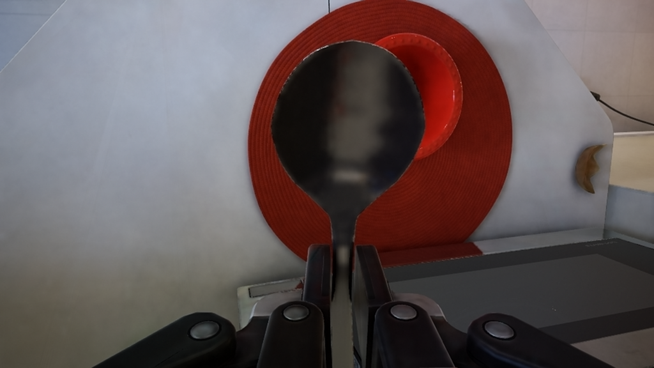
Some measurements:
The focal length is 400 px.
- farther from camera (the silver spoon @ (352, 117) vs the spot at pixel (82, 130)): spot at pixel (82, 130)
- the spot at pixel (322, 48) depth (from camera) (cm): 7.9
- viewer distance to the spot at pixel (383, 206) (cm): 54.4
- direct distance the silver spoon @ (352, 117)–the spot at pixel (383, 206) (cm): 45.3
